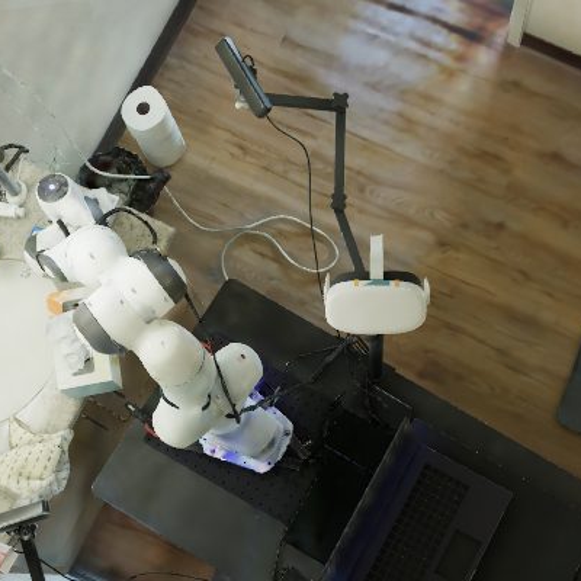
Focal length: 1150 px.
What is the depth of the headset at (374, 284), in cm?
215.5
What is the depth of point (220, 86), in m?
3.806
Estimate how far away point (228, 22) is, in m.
3.865
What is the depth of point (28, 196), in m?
2.798
